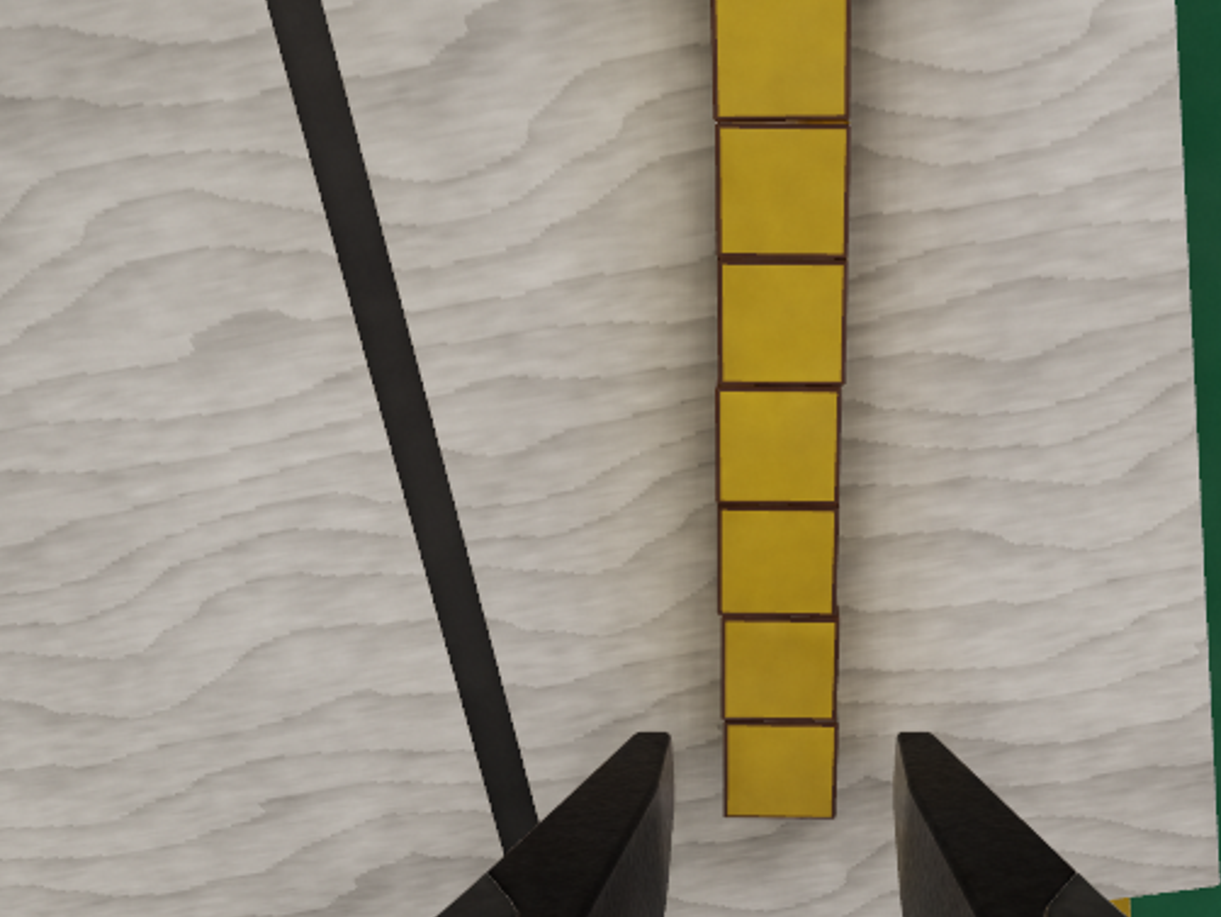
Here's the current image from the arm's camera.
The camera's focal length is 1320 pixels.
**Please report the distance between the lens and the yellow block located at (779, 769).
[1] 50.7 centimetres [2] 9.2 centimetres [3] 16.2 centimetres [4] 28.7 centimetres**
[3] 16.2 centimetres

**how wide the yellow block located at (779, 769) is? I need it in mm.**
14 millimetres

